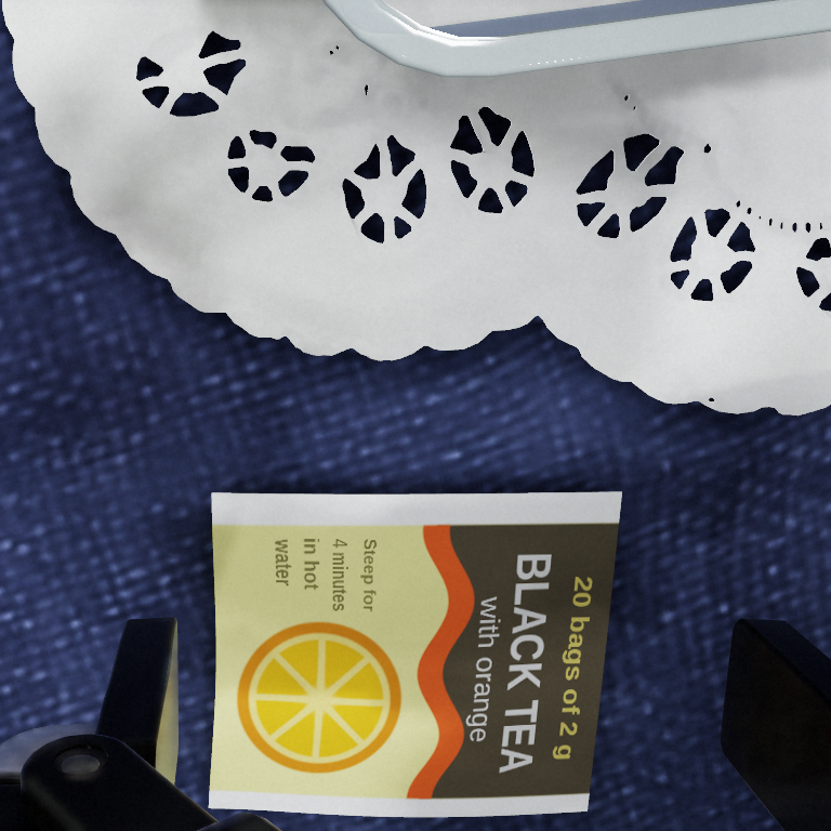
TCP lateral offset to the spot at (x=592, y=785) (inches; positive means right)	1
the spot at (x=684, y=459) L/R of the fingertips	right
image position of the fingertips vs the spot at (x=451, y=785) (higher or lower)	higher
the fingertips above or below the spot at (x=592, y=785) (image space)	above
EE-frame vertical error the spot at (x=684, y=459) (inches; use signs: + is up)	1
